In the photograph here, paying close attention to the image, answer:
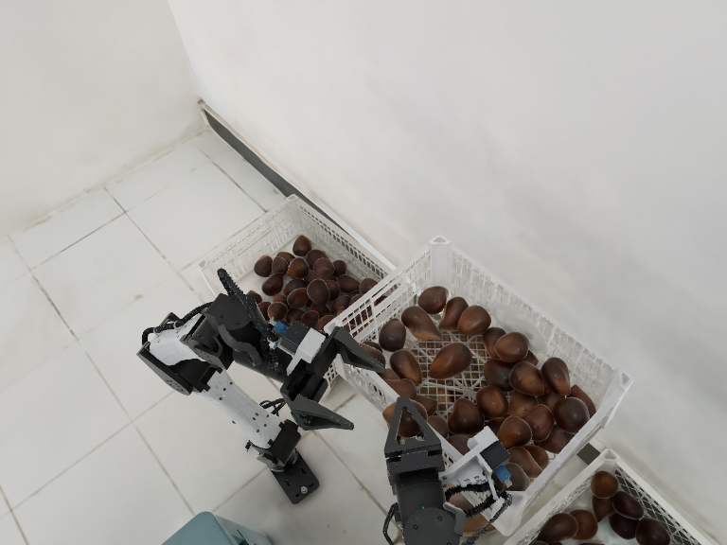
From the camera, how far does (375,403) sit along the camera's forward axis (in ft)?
3.616

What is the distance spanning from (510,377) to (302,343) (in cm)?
41.0

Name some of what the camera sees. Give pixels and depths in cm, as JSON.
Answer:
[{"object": "white crate", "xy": [609, 404], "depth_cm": 91.1}]

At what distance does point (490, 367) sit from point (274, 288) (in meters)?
0.692

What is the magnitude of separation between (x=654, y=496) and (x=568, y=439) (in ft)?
0.966

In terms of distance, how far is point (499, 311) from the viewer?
1.098 m

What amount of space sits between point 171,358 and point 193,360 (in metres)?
0.066

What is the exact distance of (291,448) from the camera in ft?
4.161

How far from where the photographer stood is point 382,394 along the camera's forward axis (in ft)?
3.376

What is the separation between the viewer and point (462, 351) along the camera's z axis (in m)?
1.082

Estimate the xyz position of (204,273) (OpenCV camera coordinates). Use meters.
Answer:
(-0.379, 0.003, 1.533)

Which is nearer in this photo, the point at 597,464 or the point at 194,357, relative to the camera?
the point at 194,357

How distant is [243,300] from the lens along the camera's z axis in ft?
2.536

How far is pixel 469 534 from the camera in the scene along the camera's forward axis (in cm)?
124.7

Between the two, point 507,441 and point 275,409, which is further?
point 275,409

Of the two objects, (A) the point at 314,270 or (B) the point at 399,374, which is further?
(A) the point at 314,270

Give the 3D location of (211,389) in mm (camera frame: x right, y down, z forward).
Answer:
(-273, 210, 1152)

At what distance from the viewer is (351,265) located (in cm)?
162.9
